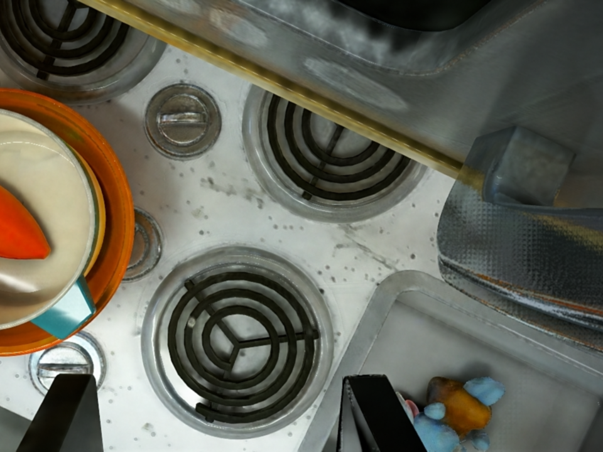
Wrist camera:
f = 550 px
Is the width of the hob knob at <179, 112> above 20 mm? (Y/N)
Y.
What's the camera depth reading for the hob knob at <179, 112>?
Approximately 372 mm.
